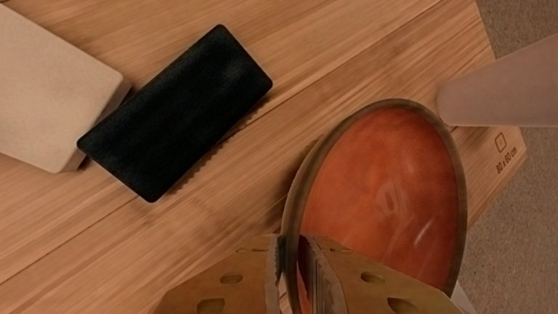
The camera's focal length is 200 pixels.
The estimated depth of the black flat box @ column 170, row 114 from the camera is 14.2 cm.
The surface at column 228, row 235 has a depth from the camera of 18.3 cm.
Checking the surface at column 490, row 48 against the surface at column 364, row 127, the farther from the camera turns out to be the surface at column 490, row 48.
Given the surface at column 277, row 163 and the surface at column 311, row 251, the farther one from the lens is the surface at column 277, row 163.
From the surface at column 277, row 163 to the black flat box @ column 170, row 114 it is 10.0 cm.
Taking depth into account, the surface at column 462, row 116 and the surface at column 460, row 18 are 15.3 cm apart.
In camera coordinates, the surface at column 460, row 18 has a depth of 28.5 cm.
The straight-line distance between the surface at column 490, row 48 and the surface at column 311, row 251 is 42.8 cm.
